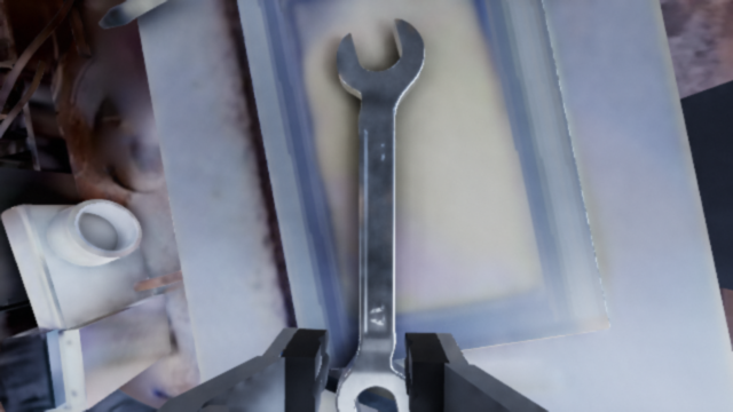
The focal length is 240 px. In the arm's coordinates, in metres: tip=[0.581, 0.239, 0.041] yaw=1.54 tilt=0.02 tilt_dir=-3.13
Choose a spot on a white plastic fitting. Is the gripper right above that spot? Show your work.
White plastic fitting: pixel (52, 254)
Spot straight below the gripper: (369, 317)
Offset right in the image ≈ -0.325 m
Offset up in the image ≈ -0.001 m
Image right, in the arm's axes = (cos(yaw), sin(yaw)) = (cos(1.54), sin(1.54)) = (0.031, 1.000)
Image up, in the arm's axes = (-sin(yaw), cos(yaw)) = (-1.000, 0.031)
Move = offset right × image right + offset up × image up = -0.325 × (0.031, 1.000) + (-0.001) × (-1.000, 0.031) = (-0.009, -0.325) m
Target = tip + move = (0.581, 0.239) + (-0.009, -0.325) = (0.572, -0.086) m
Distance to move = √((-0.009)² + (-0.325)²) = 0.325 m
Lined up (within 0.02 m)? 0.325 ≥ 0.02, so no
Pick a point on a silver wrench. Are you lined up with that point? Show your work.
Silver wrench: pixel (381, 97)
Spot straight below the gripper: (369, 317)
Offset right in the image ≈ 0.005 m
Offset up in the image ≈ 0.095 m
Image right, in the arm's axes = (cos(yaw), sin(yaw)) = (cos(1.54), sin(1.54)) = (0.031, 1.000)
Image up, in the arm's axes = (-sin(yaw), cos(yaw)) = (-1.000, 0.031)
Move = offset right × image right + offset up × image up = 0.005 × (0.031, 1.000) + 0.095 × (-1.000, 0.031) = (-0.095, 0.008) m
Target = tip + move = (0.581, 0.239) + (-0.095, 0.008) = (0.486, 0.247) m
Distance to move = √((-0.095)² + 0.008²) = 0.095 m
Lined up (within 0.02 m)? 0.095 ≥ 0.02, so no
